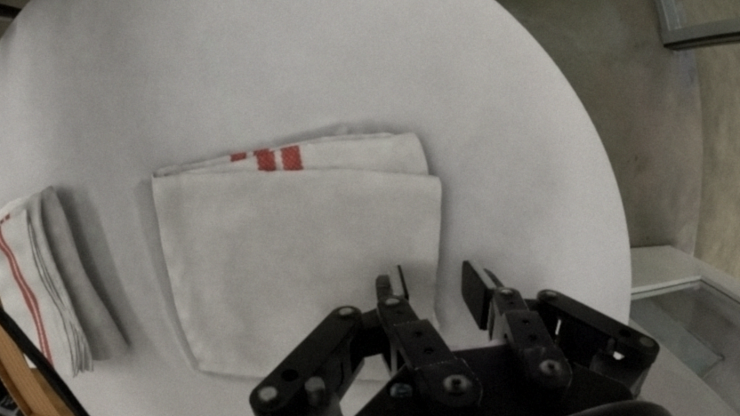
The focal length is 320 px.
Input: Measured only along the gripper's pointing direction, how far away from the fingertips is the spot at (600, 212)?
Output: 0.7in.
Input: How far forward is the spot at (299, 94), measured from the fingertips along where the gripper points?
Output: 0.8in.
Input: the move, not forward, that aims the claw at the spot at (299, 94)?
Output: Left 2.7in / up 3.9in.
